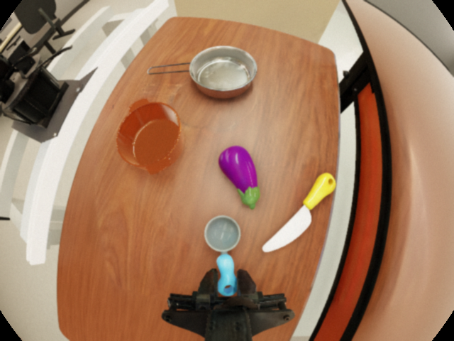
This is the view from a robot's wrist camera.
Operator: can u tell if the yellow-handled knife near (329,184) is left or right of gripper
Robot: right
Operator: I need to know which of the purple eggplant near (235,156) and the orange pot near (161,128) is closer to the gripper fingertips.
Robot: the purple eggplant
Operator: how far is the hand from the silver pan near (223,77) at the finger tips
Use centimeters.
Robot: 27.5 centimetres
Operator: What's the approach-axis offset to the yellow-handled knife near (329,184) from the fingertips? Use centimeters.
Robot: 4.6 centimetres
